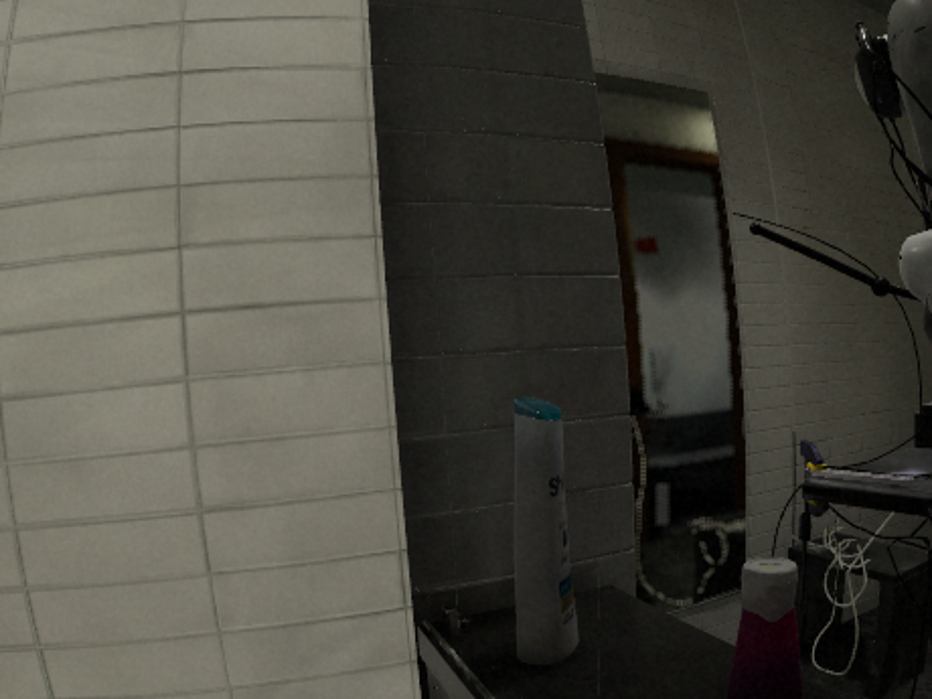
Measured along its longest side, the white shampoo bottle at <556, 602> is about 21.4 centimetres.
Out of the white shampoo bottle at <556, 602> and the pink bottle at <774, 653>, the one further from the camera is the white shampoo bottle.
From the image, the width of the white shampoo bottle at <556, 602> is estimated at 4.3 centimetres.
The pink bottle at <774, 653> and the white shampoo bottle at <556, 602> are 18.2 centimetres apart.
